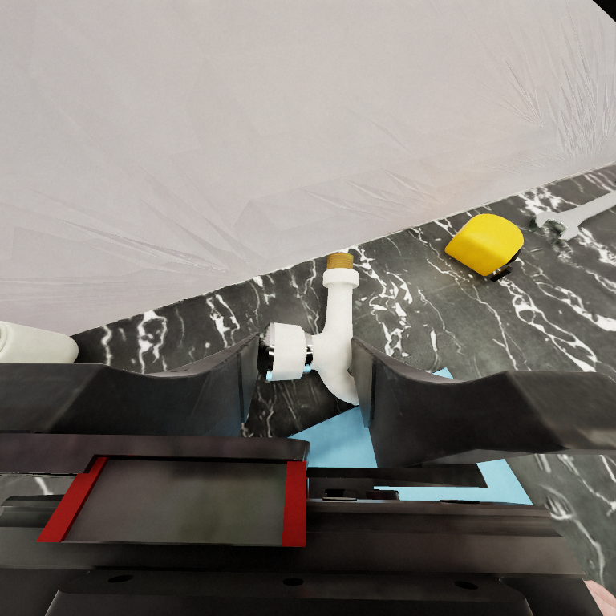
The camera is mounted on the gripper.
Range to the silver wrench at (573, 216)?
~23.5 cm
For this image, determine the depth of the white tap at (306, 351).
~12.6 cm
Estimate, in the real 3D scene, the distance from the white tap at (306, 351) to point (461, 277).
~19.3 cm
Give me the depth of point (26, 330).
~13.0 cm
Could you estimate how far the yellow rounded block at (495, 251) is from the camera?
~18.3 cm
